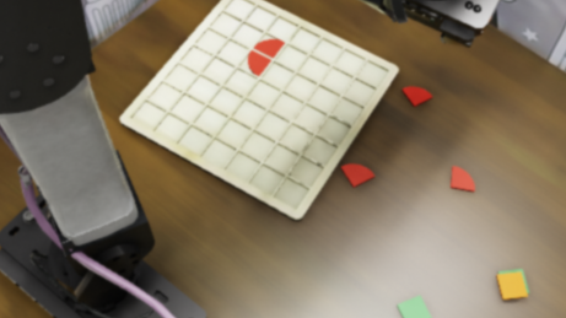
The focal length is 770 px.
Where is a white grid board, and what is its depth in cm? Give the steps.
Location: (211, 119)
Edge pixels: (177, 50), (349, 146)
Size in the image = √((349 - 177)² + (146 - 50)²) = 197 px
True size ≈ 21.9 cm
Depth = focal length · true size / size in the image = 770 · 21.9 / 197 = 85.6 cm
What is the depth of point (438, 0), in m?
0.53
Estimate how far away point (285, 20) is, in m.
0.88
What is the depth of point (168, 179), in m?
0.77
